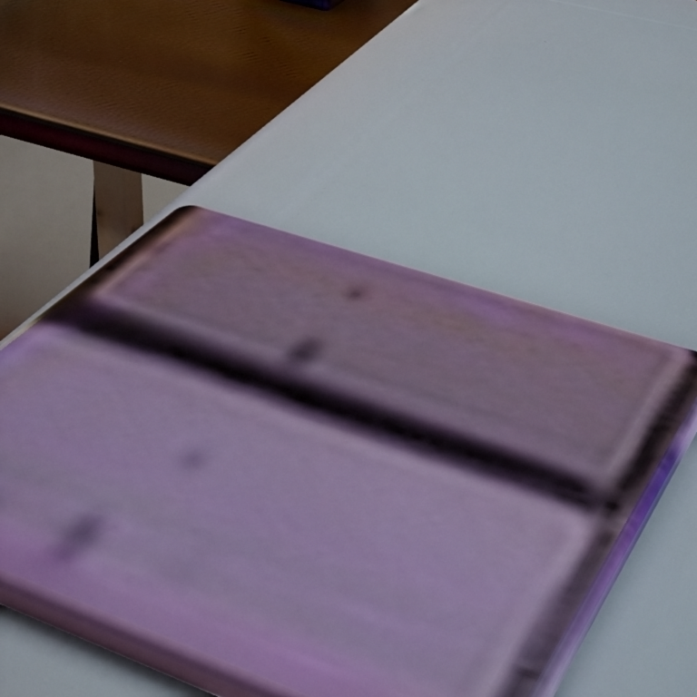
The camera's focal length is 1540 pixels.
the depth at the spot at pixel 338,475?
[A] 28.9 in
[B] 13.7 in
B
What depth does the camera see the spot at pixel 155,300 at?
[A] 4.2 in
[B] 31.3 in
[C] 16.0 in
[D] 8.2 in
C
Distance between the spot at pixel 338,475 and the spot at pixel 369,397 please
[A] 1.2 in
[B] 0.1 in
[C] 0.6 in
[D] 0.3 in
A
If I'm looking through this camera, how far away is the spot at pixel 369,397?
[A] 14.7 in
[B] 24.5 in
A
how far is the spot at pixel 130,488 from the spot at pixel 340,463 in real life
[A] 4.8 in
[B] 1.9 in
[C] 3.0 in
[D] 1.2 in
B
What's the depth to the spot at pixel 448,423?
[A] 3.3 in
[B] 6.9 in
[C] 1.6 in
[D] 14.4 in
D
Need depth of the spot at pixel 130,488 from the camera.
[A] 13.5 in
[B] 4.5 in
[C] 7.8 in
A
